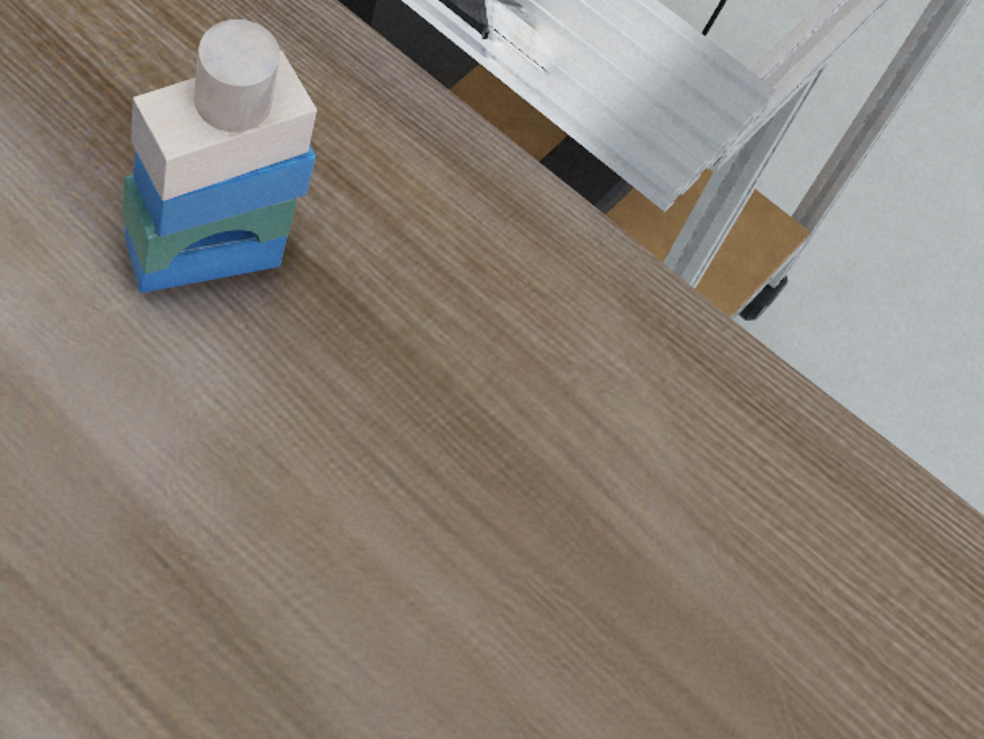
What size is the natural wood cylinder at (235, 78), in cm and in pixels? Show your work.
Actual span ≈ 4.1 cm
Edges: (229, 131), (243, 19)
Span in pixels = sqrt((243 - 229)^2 + (131 - 19)^2) = 113 px
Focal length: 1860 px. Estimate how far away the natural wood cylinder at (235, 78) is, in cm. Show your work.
Distance = focal length * actual span / span in pixels = 1860 * 4.1 / 113 = 67.5 cm
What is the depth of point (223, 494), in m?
0.72
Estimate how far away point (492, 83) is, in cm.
151.0
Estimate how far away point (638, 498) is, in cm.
73.0
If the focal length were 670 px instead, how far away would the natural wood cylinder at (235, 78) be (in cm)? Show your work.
Distance = focal length * actual span / span in pixels = 670 * 4.1 / 113 = 24.3 cm
